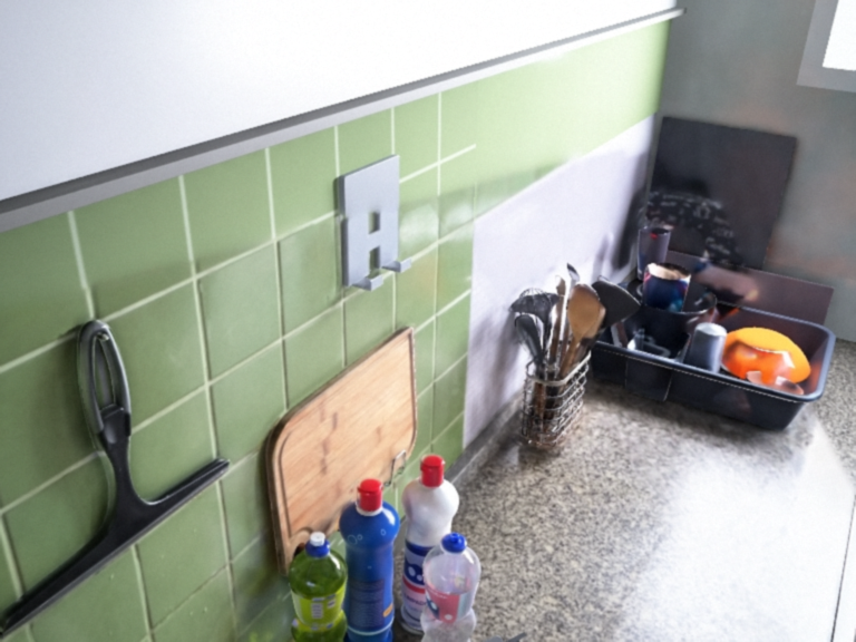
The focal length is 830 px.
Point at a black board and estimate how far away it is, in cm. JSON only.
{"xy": [703, 216], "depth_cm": 186.7}
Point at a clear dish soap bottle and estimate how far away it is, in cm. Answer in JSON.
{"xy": [443, 614], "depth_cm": 92.2}
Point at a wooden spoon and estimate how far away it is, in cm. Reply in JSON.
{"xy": [580, 321], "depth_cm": 129.5}
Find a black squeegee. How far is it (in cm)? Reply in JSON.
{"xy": [123, 497], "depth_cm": 67.8}
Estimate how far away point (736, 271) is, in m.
1.85
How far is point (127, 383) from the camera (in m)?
0.65
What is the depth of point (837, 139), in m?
1.70
